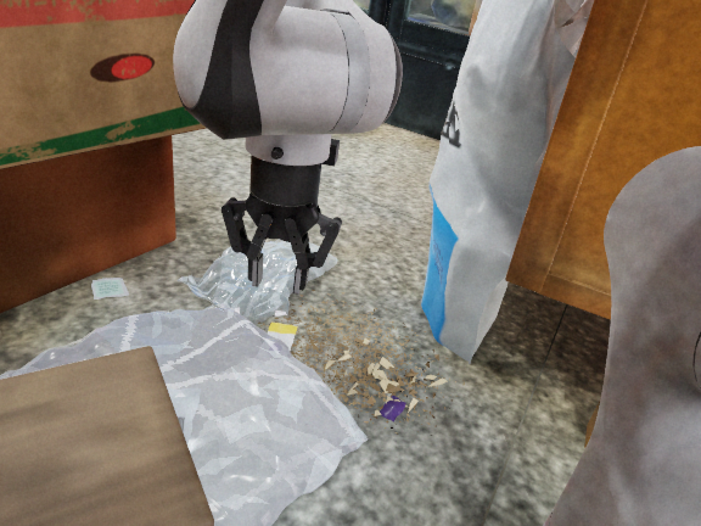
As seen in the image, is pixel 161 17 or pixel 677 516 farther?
pixel 161 17

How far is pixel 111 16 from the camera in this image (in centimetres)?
50.1

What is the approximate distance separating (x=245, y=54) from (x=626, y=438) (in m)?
0.325

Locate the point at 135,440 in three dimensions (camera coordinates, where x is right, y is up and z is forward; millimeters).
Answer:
(-111, -92, 269)

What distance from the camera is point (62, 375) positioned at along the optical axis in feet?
0.984

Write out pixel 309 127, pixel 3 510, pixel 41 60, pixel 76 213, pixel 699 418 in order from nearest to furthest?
pixel 3 510 < pixel 699 418 < pixel 309 127 < pixel 41 60 < pixel 76 213

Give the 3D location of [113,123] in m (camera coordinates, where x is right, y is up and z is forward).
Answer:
(-0.251, 0.148, 0.553)

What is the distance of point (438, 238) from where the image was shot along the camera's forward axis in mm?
683

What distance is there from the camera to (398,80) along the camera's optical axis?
1.356 ft

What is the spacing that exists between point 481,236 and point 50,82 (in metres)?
0.479

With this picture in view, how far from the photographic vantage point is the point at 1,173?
581 mm

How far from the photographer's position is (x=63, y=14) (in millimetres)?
467

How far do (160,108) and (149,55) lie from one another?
60 mm

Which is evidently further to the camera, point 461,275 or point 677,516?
point 461,275

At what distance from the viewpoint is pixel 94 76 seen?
51.4 centimetres

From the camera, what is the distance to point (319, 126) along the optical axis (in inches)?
16.06

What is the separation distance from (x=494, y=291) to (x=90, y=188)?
544 millimetres
